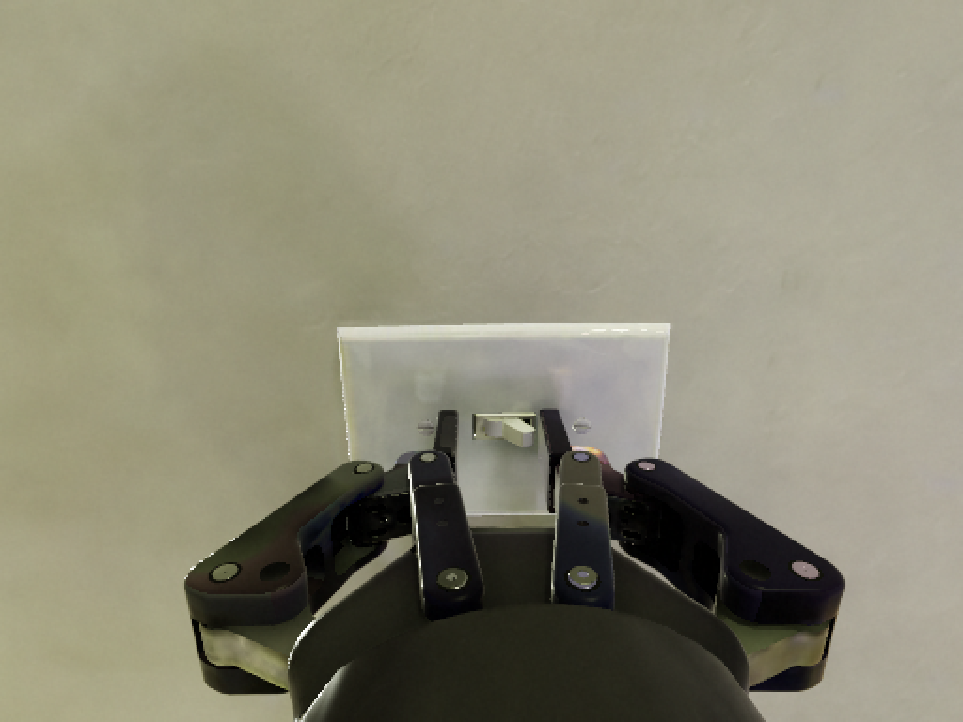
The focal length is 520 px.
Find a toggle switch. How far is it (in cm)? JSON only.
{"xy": [516, 425], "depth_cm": 19.7}
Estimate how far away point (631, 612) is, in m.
0.10
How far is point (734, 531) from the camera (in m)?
0.12
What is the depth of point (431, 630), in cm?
6.5
